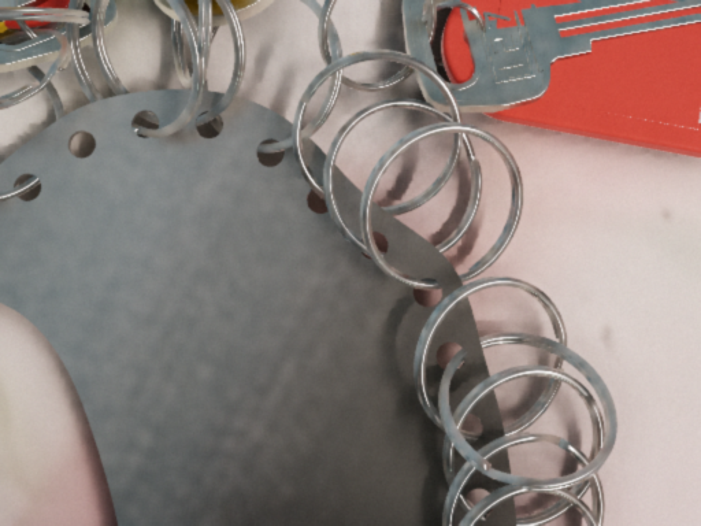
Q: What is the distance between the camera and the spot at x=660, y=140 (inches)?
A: 4.0
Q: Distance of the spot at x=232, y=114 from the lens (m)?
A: 0.104
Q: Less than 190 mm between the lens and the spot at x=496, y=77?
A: yes
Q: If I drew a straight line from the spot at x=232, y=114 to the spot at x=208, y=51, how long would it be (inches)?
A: 0.4
